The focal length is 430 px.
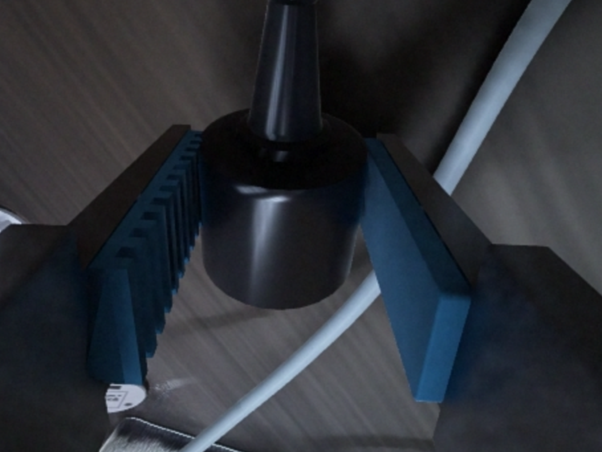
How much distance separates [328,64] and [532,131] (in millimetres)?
44

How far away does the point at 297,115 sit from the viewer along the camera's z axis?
0.070 metres

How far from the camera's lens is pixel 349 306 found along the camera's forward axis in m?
0.114

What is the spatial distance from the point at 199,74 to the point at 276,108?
47 mm

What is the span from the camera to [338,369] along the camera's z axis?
161 mm

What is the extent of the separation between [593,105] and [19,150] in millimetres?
178

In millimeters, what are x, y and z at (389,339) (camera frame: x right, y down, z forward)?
(27, 35, 140)

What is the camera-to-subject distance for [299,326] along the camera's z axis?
0.154 metres

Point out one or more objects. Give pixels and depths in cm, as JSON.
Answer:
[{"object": "black lamp", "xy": [267, 245], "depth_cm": 7.4}]

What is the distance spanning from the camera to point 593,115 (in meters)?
0.080

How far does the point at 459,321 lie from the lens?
0.145 ft

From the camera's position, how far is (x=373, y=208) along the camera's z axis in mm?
73

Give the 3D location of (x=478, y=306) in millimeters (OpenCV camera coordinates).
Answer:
(16, 7, 42)

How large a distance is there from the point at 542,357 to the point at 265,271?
0.052m

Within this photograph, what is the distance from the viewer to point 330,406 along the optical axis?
0.585ft
